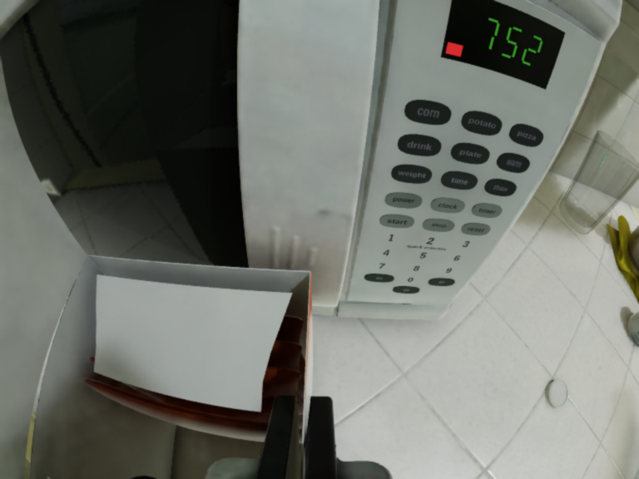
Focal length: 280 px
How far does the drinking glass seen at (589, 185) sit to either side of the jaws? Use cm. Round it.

right: 36 centimeters

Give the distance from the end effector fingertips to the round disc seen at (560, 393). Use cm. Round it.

25 centimeters

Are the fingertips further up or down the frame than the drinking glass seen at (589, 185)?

down

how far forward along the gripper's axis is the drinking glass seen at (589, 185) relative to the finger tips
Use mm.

164 millimeters

